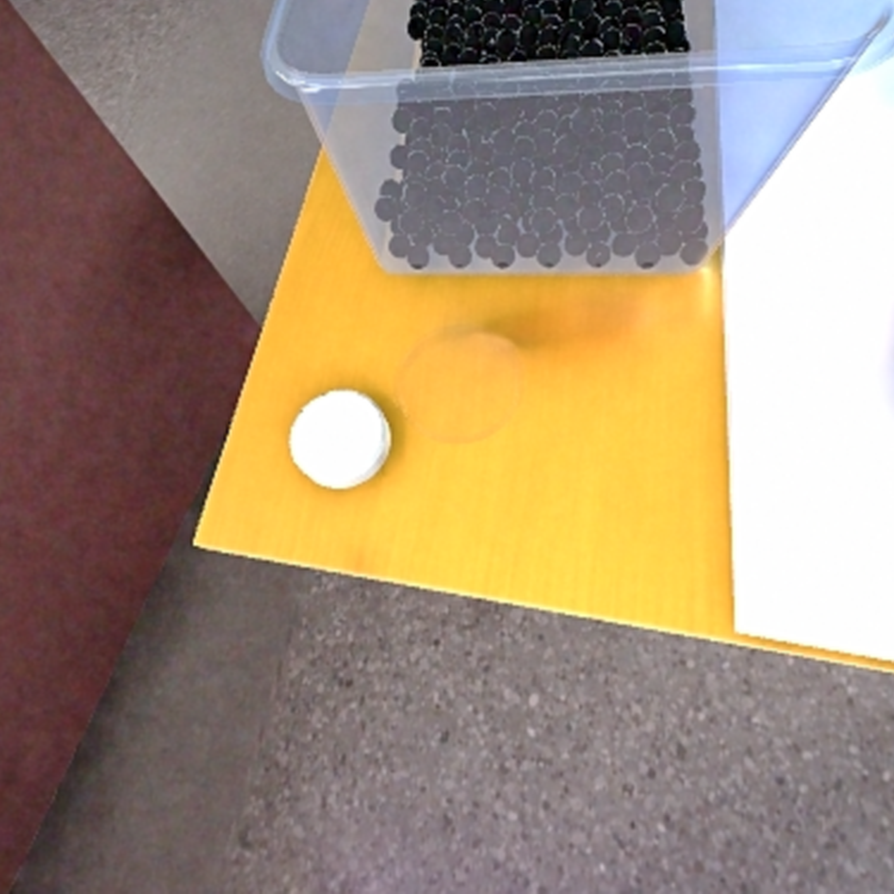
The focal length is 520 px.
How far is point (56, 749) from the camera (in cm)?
57.7
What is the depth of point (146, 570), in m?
0.646
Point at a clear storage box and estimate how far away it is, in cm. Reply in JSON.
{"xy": [504, 177], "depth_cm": 23.1}
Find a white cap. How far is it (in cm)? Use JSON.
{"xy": [330, 437], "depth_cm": 27.0}
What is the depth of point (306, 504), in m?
0.275
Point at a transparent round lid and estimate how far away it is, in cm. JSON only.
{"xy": [475, 385], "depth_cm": 28.3}
